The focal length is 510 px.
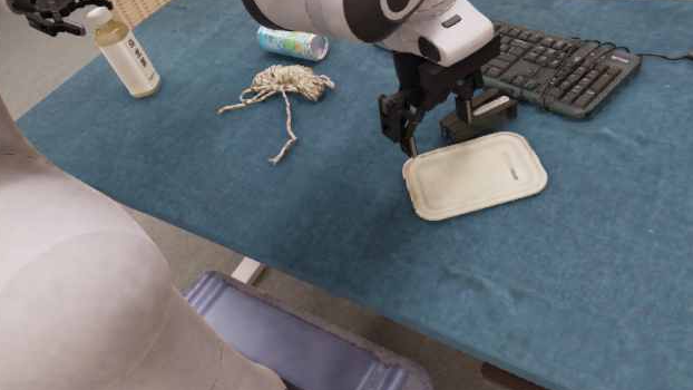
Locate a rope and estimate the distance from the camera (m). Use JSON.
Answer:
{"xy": [308, 89], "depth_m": 0.890}

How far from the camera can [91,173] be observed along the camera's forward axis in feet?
3.091

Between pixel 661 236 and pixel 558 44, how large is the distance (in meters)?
0.373

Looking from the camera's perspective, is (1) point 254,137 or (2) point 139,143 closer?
(1) point 254,137

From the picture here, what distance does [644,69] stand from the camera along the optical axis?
749mm

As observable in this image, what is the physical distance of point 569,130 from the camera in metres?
0.706

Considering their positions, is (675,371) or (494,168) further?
(494,168)

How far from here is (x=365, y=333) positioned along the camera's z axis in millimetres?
1427

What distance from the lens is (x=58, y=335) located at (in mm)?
220

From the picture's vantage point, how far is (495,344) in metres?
0.533

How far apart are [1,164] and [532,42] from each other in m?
0.776

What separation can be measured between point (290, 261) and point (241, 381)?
23.0cm

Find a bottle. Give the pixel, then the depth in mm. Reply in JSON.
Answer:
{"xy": [137, 69], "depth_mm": 1036}

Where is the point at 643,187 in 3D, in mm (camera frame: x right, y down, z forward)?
(360, -9, 614)

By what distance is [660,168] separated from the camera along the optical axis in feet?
2.054

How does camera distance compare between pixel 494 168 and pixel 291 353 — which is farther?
pixel 291 353

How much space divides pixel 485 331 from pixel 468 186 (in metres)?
0.210

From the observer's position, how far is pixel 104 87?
116.2 cm

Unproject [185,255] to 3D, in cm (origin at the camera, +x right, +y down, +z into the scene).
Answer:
(-57.4, 21.6, 181.4)

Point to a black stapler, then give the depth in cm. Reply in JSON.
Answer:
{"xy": [488, 116], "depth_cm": 72.7}

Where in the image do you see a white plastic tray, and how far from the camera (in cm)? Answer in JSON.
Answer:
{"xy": [479, 171], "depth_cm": 69.6}
